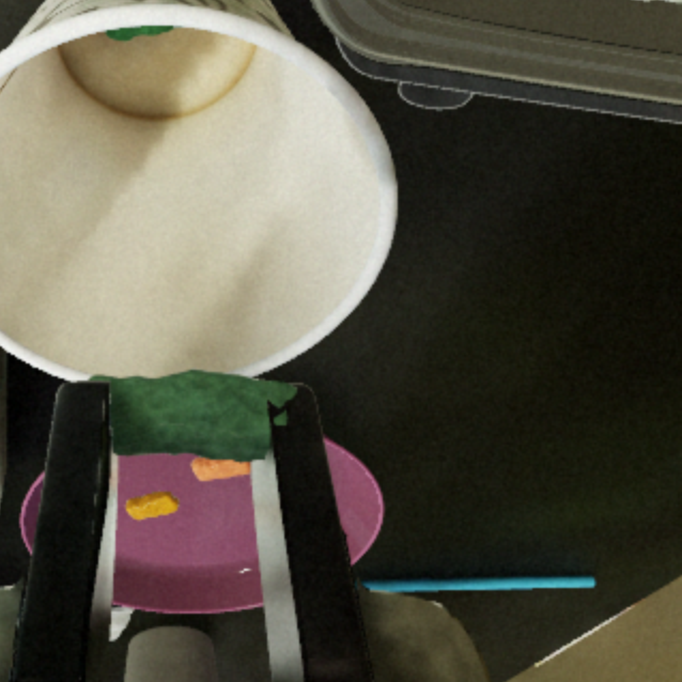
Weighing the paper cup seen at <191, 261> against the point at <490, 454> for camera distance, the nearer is the paper cup seen at <191, 261>.
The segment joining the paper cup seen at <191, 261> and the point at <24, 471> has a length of 23.5 centimetres.
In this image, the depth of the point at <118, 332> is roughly 16.2 centimetres.
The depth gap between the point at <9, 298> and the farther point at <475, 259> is 16.6 centimetres.
